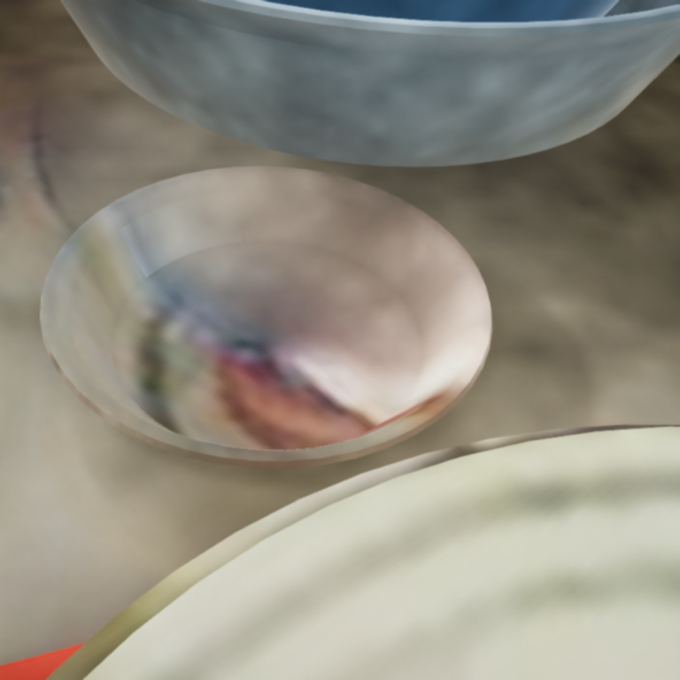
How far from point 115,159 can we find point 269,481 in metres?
0.13

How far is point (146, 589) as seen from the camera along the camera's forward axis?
18.7 centimetres

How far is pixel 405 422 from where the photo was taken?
198mm

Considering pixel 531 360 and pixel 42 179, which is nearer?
pixel 531 360

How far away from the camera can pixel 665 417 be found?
23.2 cm

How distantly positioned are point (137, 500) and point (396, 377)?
0.06 meters

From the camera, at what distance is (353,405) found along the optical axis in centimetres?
22.1

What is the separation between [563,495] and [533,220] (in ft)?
0.58

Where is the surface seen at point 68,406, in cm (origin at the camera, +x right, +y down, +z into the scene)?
(-5.9, 1.5, 21.9)

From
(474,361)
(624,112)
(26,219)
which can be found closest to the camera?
(474,361)

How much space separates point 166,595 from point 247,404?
0.342 feet

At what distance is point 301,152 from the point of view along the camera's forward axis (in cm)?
26.0

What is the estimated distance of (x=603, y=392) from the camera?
0.24 m

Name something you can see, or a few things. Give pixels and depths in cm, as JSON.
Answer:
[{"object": "saucer", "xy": [209, 329], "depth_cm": 23.7}, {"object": "big bowl", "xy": [598, 63], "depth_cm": 23.5}]

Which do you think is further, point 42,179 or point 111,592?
point 42,179

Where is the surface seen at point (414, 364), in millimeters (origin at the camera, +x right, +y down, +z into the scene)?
(17, 6, 231)

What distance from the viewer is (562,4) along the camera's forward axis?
0.848ft

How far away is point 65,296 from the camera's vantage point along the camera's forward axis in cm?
22.0
